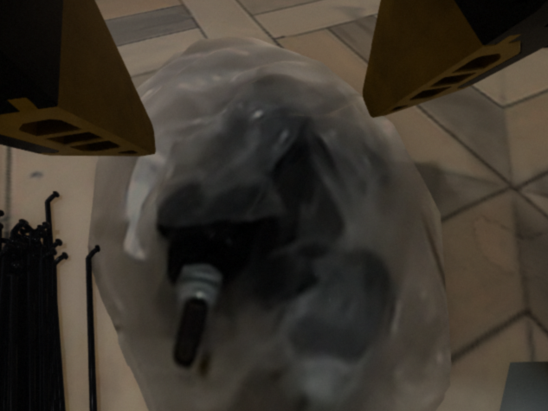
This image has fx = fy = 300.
Give me the direct distance from pixel (452, 79) to pixel (376, 160). Give it in cm. Reply in plain English.
Best guess: 7.9 centimeters.
Given 6 centimeters, is pixel (452, 79) nearer the camera than that? Reply YES or NO.
NO.
Estimate depth: pixel (376, 160). Give it in cm. Reply in plain English.
It's roughly 17.9 centimeters from the lens.
